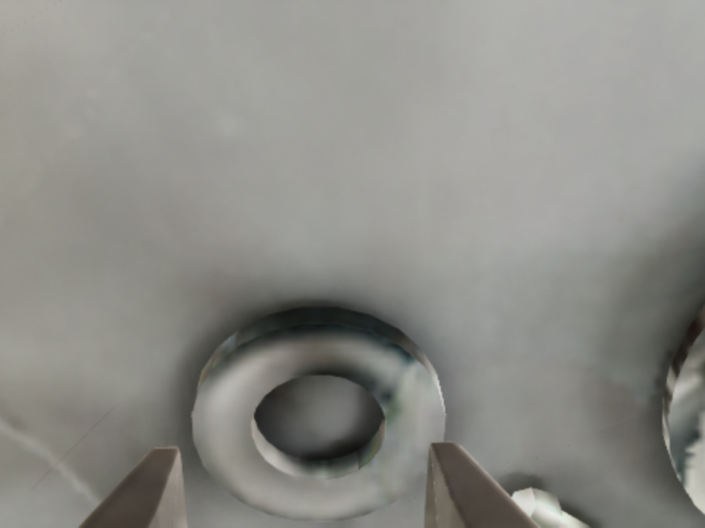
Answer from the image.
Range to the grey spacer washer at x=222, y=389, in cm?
12.7
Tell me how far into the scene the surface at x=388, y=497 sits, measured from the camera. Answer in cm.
13.7
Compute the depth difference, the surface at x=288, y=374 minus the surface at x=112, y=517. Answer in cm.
3.5
